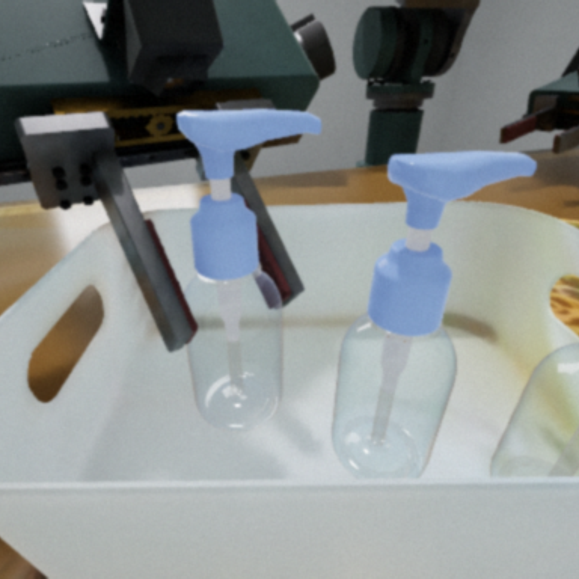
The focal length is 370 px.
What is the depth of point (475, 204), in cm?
18.0
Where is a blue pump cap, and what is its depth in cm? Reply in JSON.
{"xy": [409, 284], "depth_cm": 9.2}
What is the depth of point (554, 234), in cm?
15.8
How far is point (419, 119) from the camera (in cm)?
69.8
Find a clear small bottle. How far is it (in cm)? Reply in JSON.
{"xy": [243, 326], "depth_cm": 11.1}
